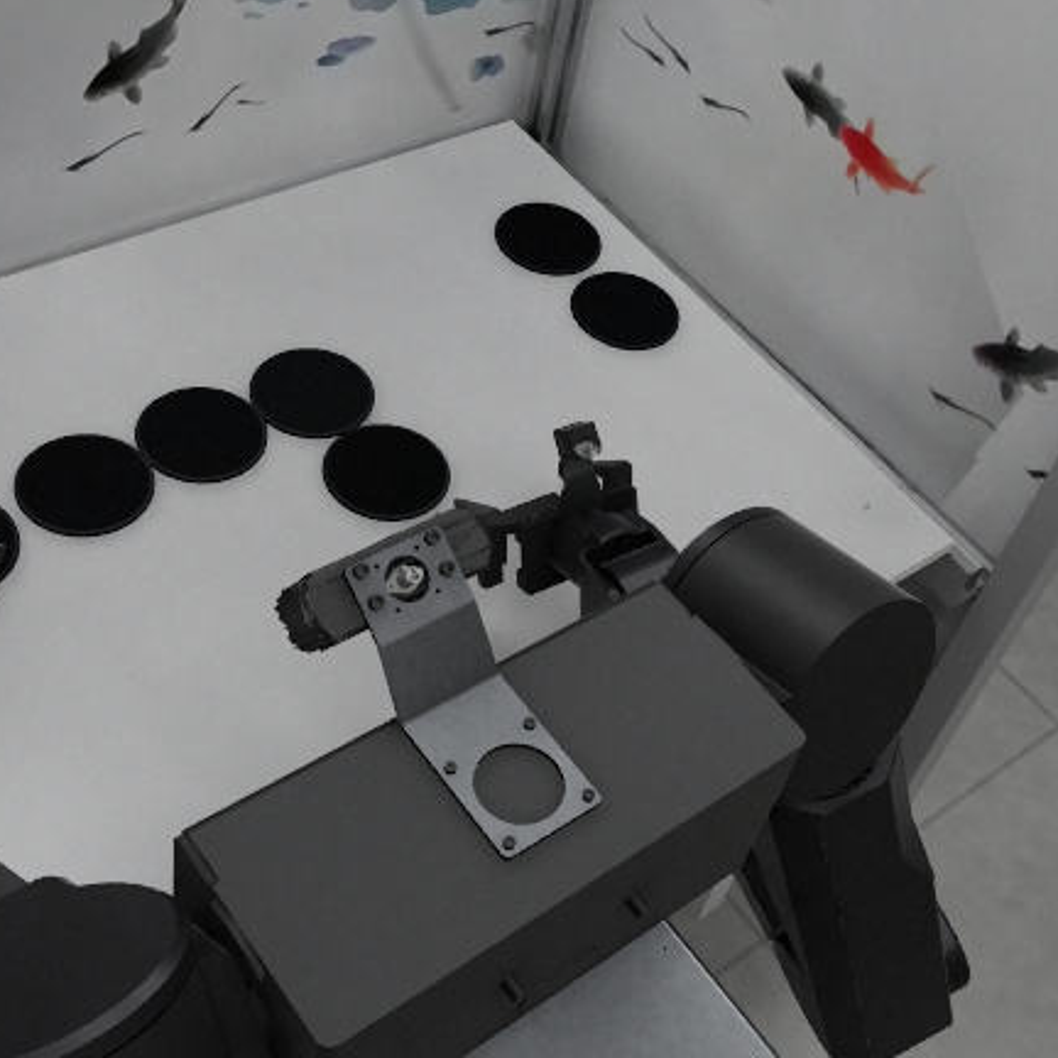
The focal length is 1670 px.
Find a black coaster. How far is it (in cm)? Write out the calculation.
Location: (368, 459)
Edge pixels: (321, 472), (450, 472)
Apparent size = 450 - 321 = 129 px
Actual size ≈ 11.3 cm
Distance from the camera = focal length * actual size / apparent size = 1670 * 11.3 / 129 = 146.3 cm
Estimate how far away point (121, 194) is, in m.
1.59
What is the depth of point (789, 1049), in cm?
198.7
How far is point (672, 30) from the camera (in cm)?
170.4
